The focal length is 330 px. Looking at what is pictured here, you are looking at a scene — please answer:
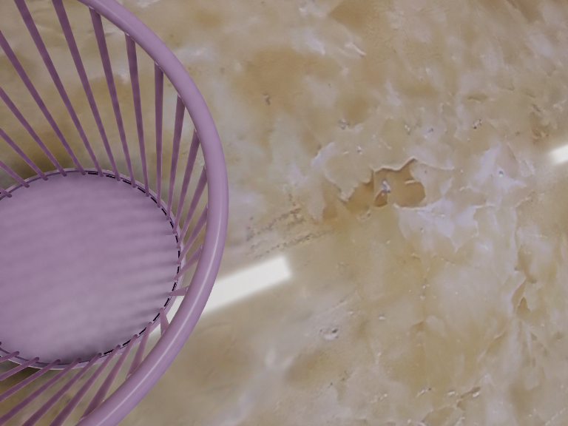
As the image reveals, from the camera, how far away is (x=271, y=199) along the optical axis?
0.165 metres

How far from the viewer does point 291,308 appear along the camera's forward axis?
0.510 feet

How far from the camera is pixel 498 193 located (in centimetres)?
22.3

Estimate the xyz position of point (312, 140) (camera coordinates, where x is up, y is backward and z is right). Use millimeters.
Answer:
(40, -182, 16)

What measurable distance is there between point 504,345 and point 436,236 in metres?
0.075

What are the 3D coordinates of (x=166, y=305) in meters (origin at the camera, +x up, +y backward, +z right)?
(-0.038, -0.134, -0.048)

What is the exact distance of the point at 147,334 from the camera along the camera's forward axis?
0.089 meters

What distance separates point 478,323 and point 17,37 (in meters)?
0.272

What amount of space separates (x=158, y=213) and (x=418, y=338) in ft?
0.480

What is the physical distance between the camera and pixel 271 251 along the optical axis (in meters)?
0.159

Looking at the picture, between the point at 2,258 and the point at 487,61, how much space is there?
0.321 meters

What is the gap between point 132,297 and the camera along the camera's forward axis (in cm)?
13.1

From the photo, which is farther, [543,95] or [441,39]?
[543,95]

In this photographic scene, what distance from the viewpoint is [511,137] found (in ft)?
0.794

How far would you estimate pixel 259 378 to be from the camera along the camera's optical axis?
0.470ft

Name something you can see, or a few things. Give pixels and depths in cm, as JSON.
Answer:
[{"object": "pink ribbed holder", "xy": [83, 281], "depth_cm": 12.7}]

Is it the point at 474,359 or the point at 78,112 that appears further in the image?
the point at 474,359

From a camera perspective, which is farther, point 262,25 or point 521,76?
point 521,76
